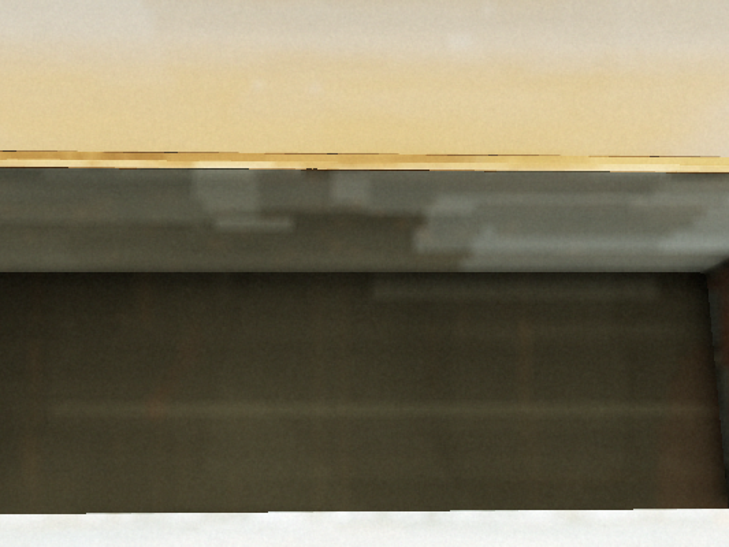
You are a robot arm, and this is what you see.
Tell me the distance from the viewpoint to the point at <188, 484>. Answer in inches.
13.4 inches
Tell me the distance from the viewpoint to the point at <647, 126>. Answer in inches.
12.4 inches
Tell me the distance from the viewpoint to the point at <627, 419>. Answer in inches.
14.1 inches
Tell me the distance from the viewpoint to the point at <728, 286>. Answer in inches.
13.9 inches
Tell me the distance from the viewpoint to the point at <357, 294>. Answer in inches.
14.1 inches
Tell me the distance from the viewpoint to the point at <343, 172>. Answer in inches.
9.8 inches
Is the point at <576, 10> less than 6 inches out from the lens?
no
For the log: distance between the point at <647, 126> and the point at <728, 286>? Answer in inches.
3.0 inches
